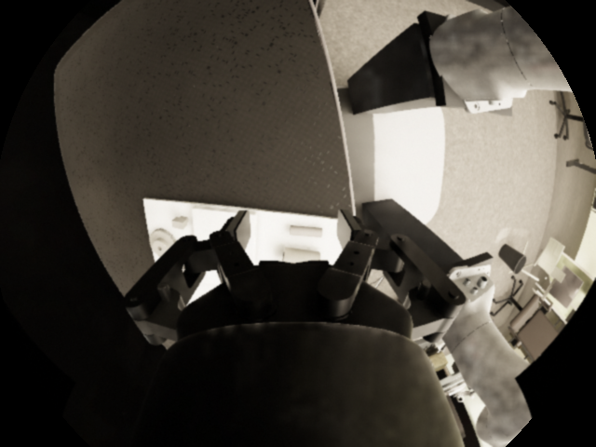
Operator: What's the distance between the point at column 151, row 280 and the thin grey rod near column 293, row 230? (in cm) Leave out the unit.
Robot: 25
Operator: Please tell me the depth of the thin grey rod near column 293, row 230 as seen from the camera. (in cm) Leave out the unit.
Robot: 32
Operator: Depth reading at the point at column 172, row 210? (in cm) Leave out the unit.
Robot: 31
